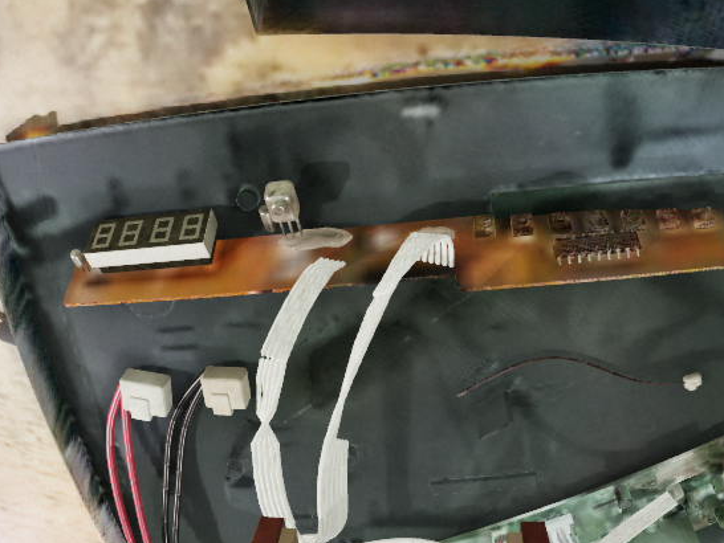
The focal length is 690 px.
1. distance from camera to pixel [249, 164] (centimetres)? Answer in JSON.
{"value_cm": 18.4}
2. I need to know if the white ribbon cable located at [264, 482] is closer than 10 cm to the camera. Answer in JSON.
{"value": false}
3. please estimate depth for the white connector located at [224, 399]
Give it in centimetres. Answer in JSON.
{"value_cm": 20.6}
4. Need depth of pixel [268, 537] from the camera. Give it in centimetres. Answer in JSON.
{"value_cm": 9.3}
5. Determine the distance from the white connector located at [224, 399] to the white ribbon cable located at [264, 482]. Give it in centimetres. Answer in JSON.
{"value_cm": 6.7}
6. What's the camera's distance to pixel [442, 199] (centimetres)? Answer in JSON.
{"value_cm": 18.3}
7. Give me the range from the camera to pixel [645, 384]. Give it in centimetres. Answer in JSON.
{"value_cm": 20.2}
